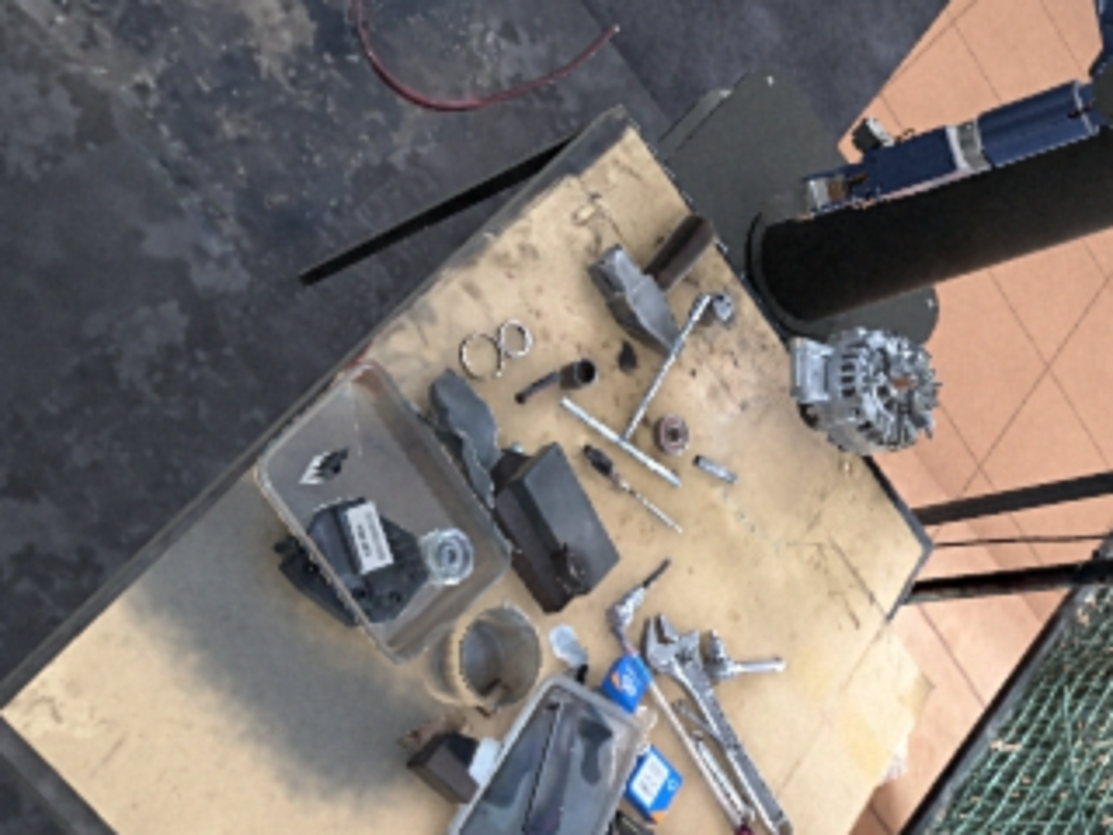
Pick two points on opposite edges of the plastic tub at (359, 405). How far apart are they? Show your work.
Actual span ≈ 22.0 cm
Edges: (308, 407), (458, 616)
Span in the image = √((458 − 308)² + (616 − 407)²) = 257 px
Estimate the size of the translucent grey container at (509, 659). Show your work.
Actual span ≈ 10.3 cm
Edges: (420, 677), (540, 647)
Span in the image = √((540 − 420)² + (677 − 647)²) = 124 px
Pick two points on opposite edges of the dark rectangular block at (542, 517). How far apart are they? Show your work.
Actual span ≈ 15.0 cm
Edges: (505, 449), (584, 594)
Span in the image = √((584 − 505)² + (594 − 449)²) = 165 px
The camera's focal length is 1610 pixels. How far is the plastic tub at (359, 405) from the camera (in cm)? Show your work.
Distance = focal length × actual span / span in the image = 1610 × 22.0 / 257 = 137.8 cm
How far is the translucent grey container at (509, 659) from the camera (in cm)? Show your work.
Distance = focal length × actual span / span in the image = 1610 × 10.3 / 124 = 133.7 cm
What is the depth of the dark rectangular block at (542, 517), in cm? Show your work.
Distance = focal length × actual span / span in the image = 1610 × 15.0 / 165 = 146.4 cm
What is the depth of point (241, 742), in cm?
125.3
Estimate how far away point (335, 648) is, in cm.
132.6
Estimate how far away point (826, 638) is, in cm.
170.3
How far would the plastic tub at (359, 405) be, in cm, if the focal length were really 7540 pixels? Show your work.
Distance = focal length × actual span / span in the image = 7540 × 22.0 / 257 = 645.4 cm
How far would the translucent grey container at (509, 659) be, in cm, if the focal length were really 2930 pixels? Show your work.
Distance = focal length × actual span / span in the image = 2930 × 10.3 / 124 = 243.4 cm
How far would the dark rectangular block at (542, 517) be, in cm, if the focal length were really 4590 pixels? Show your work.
Distance = focal length × actual span / span in the image = 4590 × 15.0 / 165 = 417.3 cm
